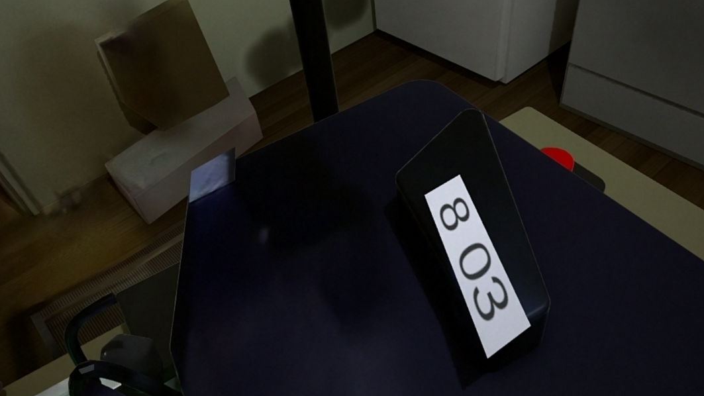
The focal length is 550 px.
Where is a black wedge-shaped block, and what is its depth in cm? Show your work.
Pixel: (459, 185)
Edge pixels: (423, 260), (523, 224)
Span in the image = sqrt((523 - 423)^2 + (260 - 224)^2) = 106 px
Real span: about 7.3 cm
Depth = focal length * real span / span in the image = 550 * 7.3 / 106 = 37.9 cm
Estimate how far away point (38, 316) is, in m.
1.677
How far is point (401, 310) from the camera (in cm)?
37.2
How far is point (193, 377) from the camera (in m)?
0.353
